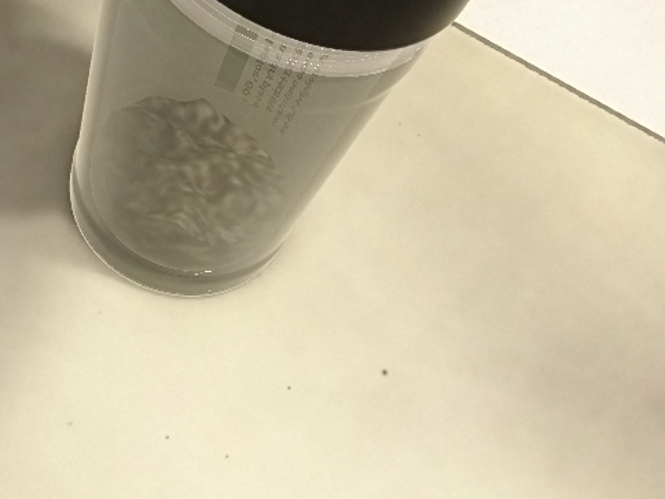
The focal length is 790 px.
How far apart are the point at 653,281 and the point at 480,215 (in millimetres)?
58

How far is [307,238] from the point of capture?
0.623 ft

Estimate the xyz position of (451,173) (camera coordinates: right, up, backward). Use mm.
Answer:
(33, 20, -214)

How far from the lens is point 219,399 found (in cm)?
16.7

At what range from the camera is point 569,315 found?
0.21m

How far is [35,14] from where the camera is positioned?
18.9cm

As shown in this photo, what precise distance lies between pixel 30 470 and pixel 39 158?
0.214 feet

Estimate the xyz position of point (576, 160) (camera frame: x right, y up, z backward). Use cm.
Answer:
(7.3, 2.7, -23.3)

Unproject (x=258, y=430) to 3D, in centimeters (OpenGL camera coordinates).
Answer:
(-1.5, -3.8, -16.7)

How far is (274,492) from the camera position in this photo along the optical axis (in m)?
0.16

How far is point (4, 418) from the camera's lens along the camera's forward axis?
15.2 centimetres

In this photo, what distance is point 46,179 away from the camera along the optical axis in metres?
0.17

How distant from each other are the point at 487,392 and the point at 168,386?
0.248 feet

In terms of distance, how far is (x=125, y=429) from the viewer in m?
0.16

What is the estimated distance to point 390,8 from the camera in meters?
0.09
